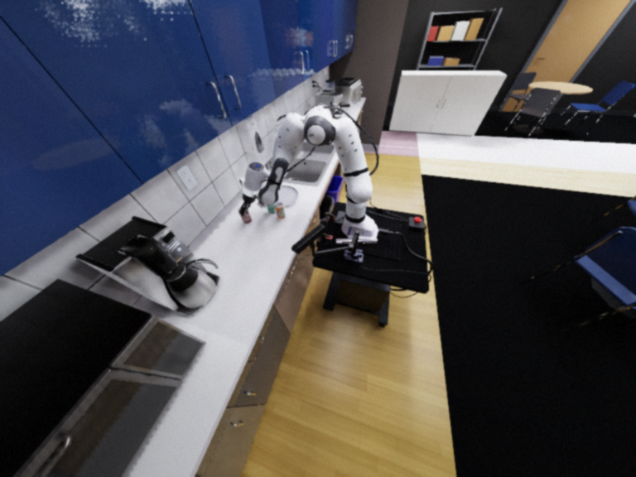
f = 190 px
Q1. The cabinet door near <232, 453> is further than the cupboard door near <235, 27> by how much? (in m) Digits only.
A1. 0.152

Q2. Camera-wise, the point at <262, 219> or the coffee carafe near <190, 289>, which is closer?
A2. coffee carafe near <190, 289>

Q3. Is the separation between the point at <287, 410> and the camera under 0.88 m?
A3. no

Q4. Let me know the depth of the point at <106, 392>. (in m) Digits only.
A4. 0.438

